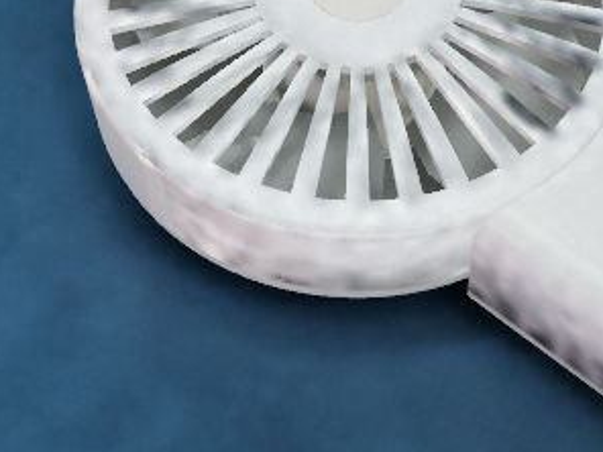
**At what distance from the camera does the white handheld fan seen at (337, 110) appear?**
36.7 cm

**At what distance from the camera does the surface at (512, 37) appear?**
35.9 cm

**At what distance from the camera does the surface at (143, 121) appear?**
35.2 cm

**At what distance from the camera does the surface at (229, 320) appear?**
36.4 cm

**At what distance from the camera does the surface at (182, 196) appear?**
34.9 cm

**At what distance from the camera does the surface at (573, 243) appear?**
34.1 cm

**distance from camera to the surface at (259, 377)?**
35.8 cm

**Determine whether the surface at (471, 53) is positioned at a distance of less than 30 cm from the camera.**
nope

